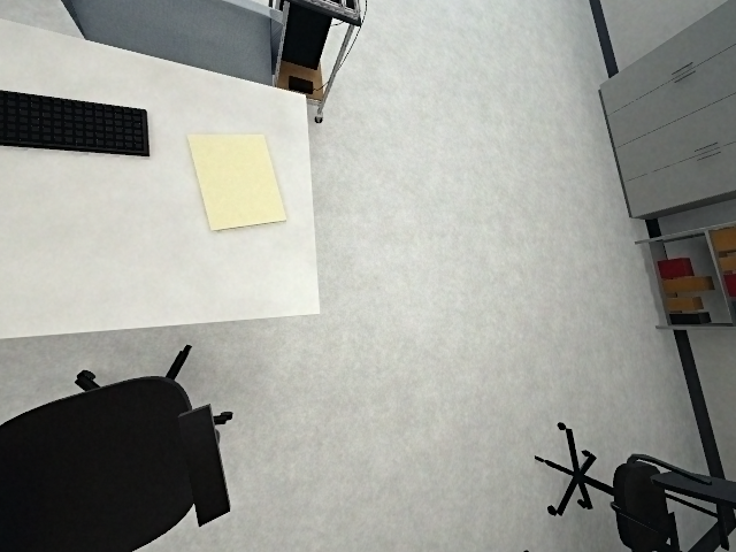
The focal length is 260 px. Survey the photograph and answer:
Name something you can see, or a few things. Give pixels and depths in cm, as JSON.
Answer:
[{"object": "black keyboard", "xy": [90, 135], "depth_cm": 53.4}]

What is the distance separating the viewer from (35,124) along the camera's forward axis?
1.598ft

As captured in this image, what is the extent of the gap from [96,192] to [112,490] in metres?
0.81

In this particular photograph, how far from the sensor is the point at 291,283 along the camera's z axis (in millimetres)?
742

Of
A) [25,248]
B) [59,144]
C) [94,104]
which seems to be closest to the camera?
[25,248]

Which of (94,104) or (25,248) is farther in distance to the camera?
(94,104)

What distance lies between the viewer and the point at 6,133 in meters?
0.46

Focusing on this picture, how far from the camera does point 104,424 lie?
64.3 cm

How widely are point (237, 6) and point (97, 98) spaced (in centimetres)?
47.5

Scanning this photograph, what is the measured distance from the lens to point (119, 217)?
1.819ft

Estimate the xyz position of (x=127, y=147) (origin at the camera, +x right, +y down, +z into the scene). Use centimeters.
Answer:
(-63.5, -32.4, 56.9)

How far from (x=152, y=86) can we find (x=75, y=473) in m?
1.08

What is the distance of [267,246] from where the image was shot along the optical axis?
0.72 m

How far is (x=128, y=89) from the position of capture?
1.979ft

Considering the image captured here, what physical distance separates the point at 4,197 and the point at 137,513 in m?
0.88

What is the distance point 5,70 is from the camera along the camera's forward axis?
48.5cm

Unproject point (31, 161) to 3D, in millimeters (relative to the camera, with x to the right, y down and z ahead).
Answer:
(-793, -263, 487)

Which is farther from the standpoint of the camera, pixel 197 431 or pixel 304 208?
pixel 304 208
